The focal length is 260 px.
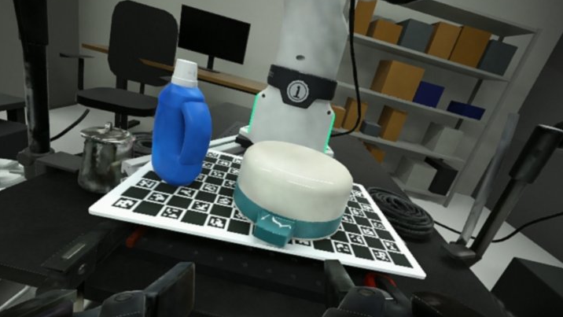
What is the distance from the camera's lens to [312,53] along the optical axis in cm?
40.4

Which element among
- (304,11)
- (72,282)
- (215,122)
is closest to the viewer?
(72,282)

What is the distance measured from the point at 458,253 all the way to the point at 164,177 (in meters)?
0.413

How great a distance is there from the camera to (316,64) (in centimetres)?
41.1

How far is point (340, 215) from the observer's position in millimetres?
264

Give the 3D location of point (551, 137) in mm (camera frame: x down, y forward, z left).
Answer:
(-26, 320, -335)

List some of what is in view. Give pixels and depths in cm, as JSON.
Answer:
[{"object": "checkered calibration board", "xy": [139, 193], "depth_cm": 25.0}, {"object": "blue bottle", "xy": [185, 119], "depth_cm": 24.7}, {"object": "shiny silver lid", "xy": [93, 132], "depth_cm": 32.0}]

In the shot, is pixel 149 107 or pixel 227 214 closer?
pixel 227 214

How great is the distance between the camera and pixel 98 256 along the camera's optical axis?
0.710 ft

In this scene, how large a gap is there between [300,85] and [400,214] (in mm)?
267

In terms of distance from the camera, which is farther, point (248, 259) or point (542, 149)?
point (542, 149)

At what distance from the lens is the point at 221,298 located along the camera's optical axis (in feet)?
0.770

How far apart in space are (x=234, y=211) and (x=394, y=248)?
0.562ft

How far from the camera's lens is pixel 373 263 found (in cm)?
24.2

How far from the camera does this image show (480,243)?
398 millimetres

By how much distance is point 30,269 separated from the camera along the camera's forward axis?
21.6 cm

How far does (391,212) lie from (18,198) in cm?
48.8

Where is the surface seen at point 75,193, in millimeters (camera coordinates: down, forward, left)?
(42, 320, 249)
